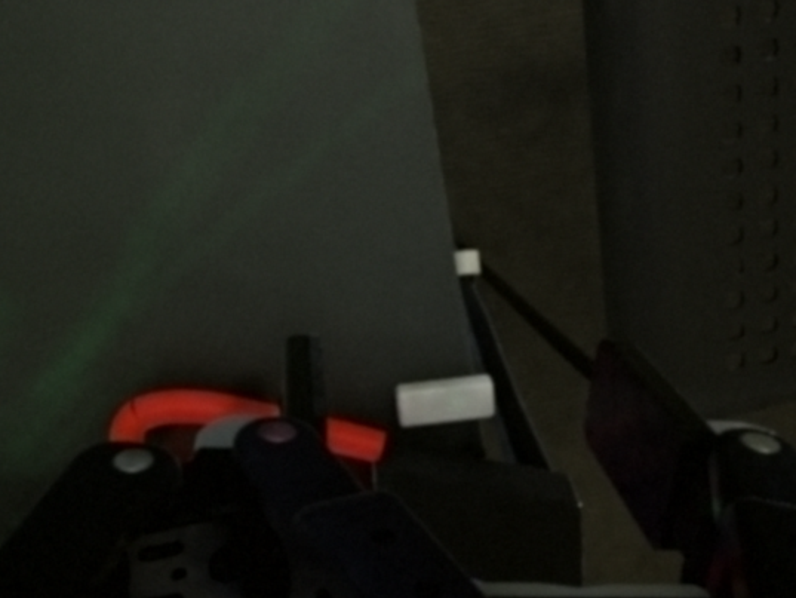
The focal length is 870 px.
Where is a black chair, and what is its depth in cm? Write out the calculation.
Pixel: (654, 101)
Opposite edges: (595, 184), (794, 184)
Span in pixels = 794 - 595 = 199 px
Actual span ≈ 11.9 cm
Depth = focal length · actual span / span in pixels = 870 · 11.9 / 199 = 52.0 cm
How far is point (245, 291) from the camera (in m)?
0.196
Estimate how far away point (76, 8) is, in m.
0.174
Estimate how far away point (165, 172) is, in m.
0.186
